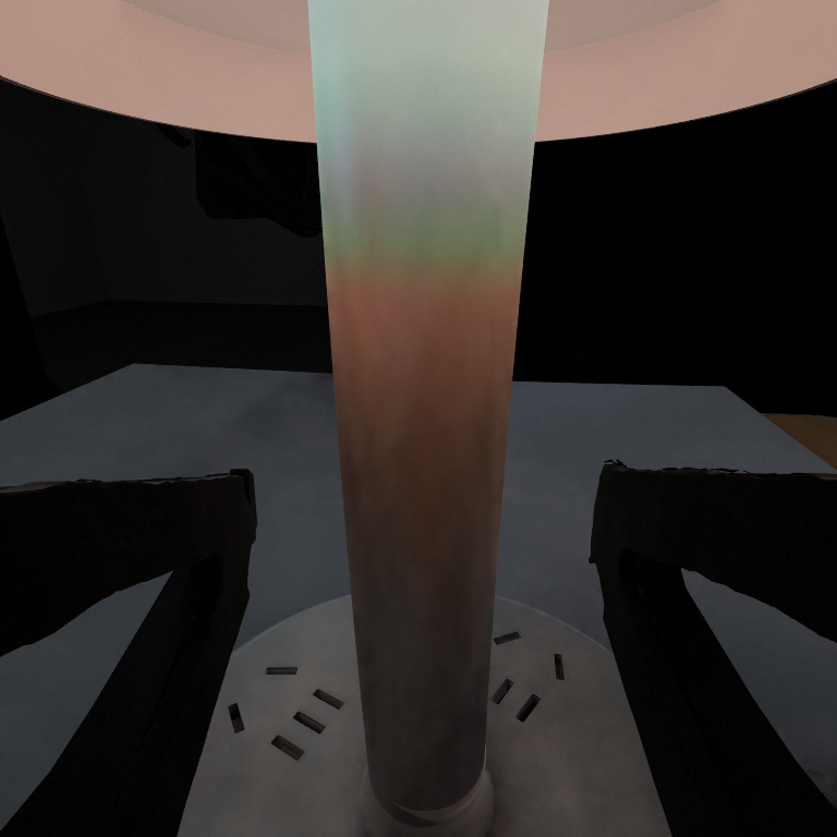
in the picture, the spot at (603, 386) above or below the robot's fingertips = above
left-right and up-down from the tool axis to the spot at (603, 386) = right: 14.9 centimeters and down: 6.8 centimeters
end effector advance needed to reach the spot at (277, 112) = 3.0 centimeters
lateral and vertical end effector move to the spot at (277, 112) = left: 2.4 centimeters and up: 5.9 centimeters
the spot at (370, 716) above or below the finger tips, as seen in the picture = below
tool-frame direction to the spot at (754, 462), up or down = down
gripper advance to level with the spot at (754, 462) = 19.4 centimeters
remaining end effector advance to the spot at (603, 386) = 33.0 centimeters
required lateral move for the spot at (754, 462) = right
